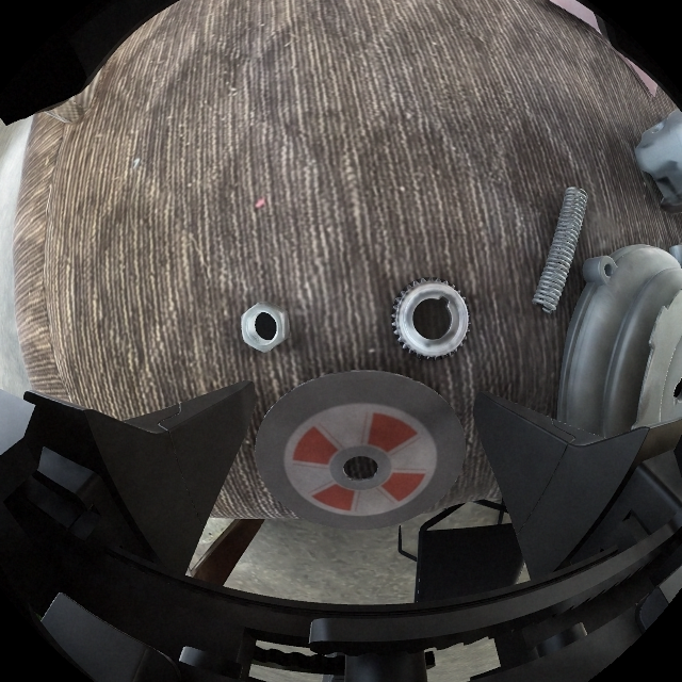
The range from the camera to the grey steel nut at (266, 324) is 12.4cm.
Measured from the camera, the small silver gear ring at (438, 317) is 11.5cm away.
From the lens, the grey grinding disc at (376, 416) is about 11.4cm away.
